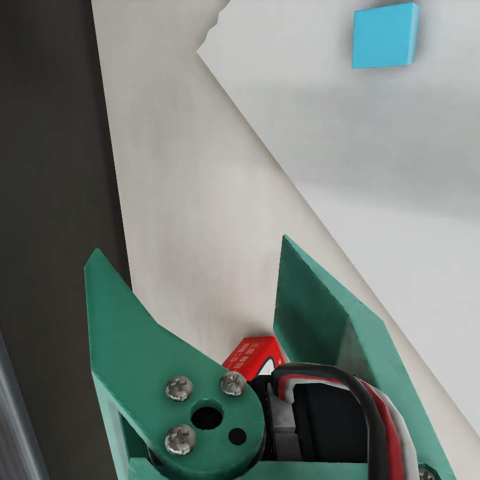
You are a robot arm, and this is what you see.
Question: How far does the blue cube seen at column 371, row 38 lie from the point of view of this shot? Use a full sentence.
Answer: Relative to the camera, the blue cube seen at column 371, row 38 sits at a depth of 0.15 m.

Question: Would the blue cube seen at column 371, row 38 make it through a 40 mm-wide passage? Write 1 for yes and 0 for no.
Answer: 1

